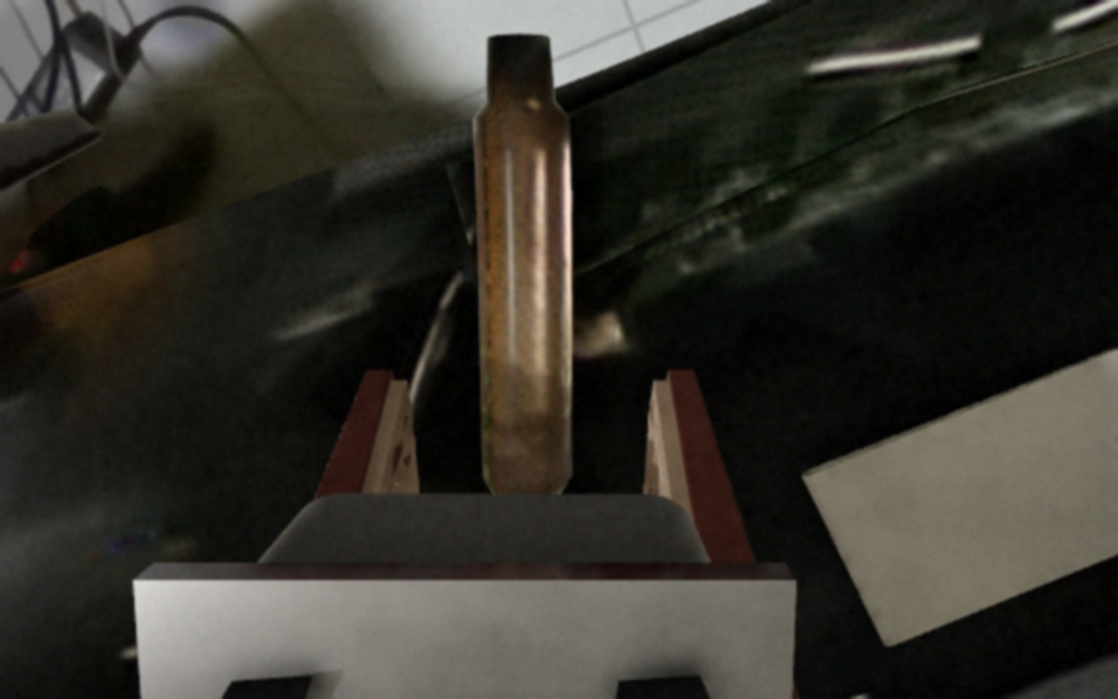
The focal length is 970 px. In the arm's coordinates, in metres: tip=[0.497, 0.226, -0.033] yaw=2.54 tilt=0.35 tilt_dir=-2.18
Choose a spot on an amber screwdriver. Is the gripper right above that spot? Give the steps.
Amber screwdriver: pixel (516, 222)
Going straight down, the gripper lands at: (532, 427)
Error right in the image ~ -0.002 m
Error up in the image ~ 0.030 m
Image right, in the arm's axes = (cos(yaw), sin(yaw)) = (cos(2.54), sin(2.54)) = (-0.824, 0.566)
Image up, in the arm's axes = (-sin(yaw), cos(yaw)) = (-0.566, -0.824)
Move = error right * image right + error up * image up = -0.002 * (-0.824, 0.566) + 0.030 * (-0.566, -0.824) = (-0.015, -0.026) m
New position = tip + move = (0.497, 0.226) + (-0.015, -0.026) = (0.482, 0.200) m
Distance to move = sqrt((-0.015)**2 + (-0.026)**2) = 0.030 m
Lined up (within 0.02 m)? 0.030 >= 0.02, so no
